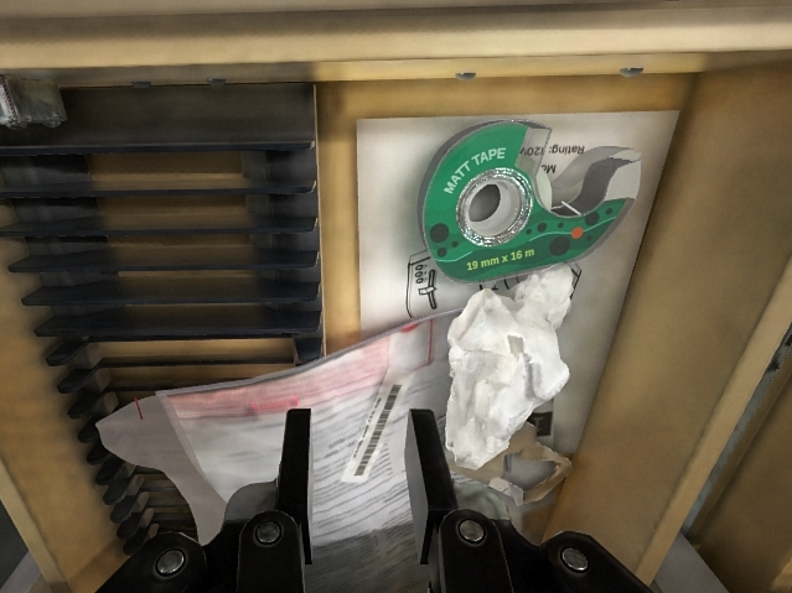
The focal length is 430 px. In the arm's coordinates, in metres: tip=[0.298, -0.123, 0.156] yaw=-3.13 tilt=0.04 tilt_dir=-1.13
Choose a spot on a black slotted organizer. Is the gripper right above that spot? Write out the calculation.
Black slotted organizer: at (181, 307)
Where the gripper would land: (353, 285)
Gap right in the image ≈ -0.098 m
Gap up in the image ≈ -0.012 m
Image right, in the arm's axes = (cos(yaw), sin(yaw)) = (cos(-3.13), sin(-3.13)) = (-1.000, -0.012)
Image up, in the arm's axes = (-sin(yaw), cos(yaw)) = (0.012, -1.000)
Move = gap right · image right + gap up · image up = -0.098 · (-1.000, -0.012) + (-0.012) · (0.012, -1.000) = (0.098, 0.013) m
New position = tip + move = (0.298, -0.123) + (0.098, 0.013) = (0.396, -0.110) m
Distance to move = √(0.098² + 0.013²) = 0.099 m
Lined up (within 0.02 m)? 0.099 ≥ 0.02, so no
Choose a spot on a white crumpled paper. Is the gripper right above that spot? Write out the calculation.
White crumpled paper: at (493, 405)
Where the gripper would land: (353, 285)
Gap right in the image ≈ 0.072 m
Gap up in the image ≈ -0.047 m
Image right, in the arm's axes = (cos(yaw), sin(yaw)) = (cos(-3.13), sin(-3.13)) = (-1.000, -0.012)
Image up, in the arm's axes = (-sin(yaw), cos(yaw)) = (0.012, -1.000)
Move = gap right · image right + gap up · image up = 0.072 · (-1.000, -0.012) + (-0.047) · (0.012, -1.000) = (-0.073, 0.046) m
New position = tip + move = (0.298, -0.123) + (-0.073, 0.046) = (0.225, -0.077) m
Distance to move = √((-0.073)² + 0.046²) = 0.086 m
Lined up (within 0.02 m)? 0.086 ≥ 0.02, so no
